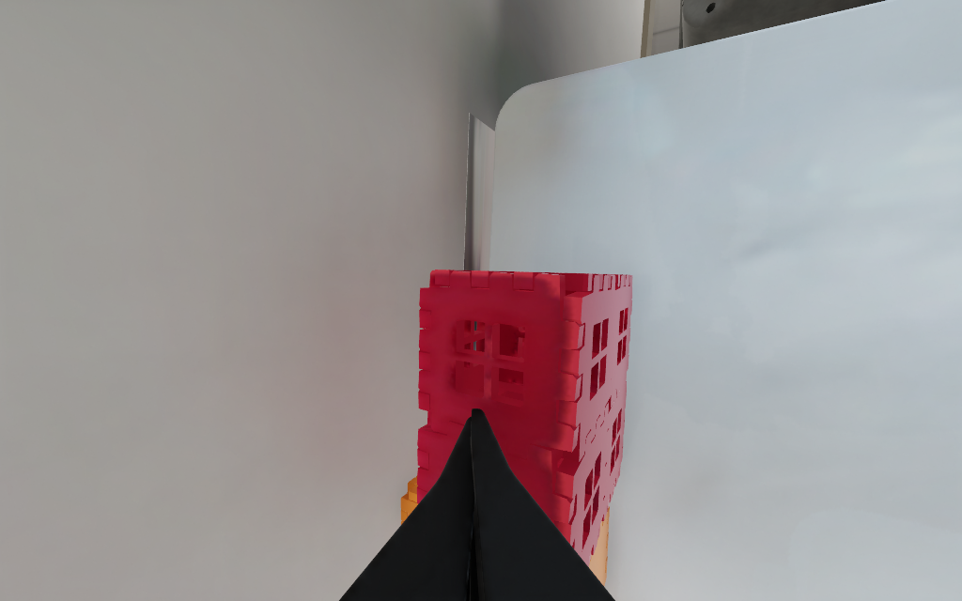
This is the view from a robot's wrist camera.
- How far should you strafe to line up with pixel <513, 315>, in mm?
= right 11
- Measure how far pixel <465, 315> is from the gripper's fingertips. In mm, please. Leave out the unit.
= 35
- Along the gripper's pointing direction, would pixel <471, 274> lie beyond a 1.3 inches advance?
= Nope.
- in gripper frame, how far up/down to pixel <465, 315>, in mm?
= up 32
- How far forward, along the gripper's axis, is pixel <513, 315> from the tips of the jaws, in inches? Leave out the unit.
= 0.3
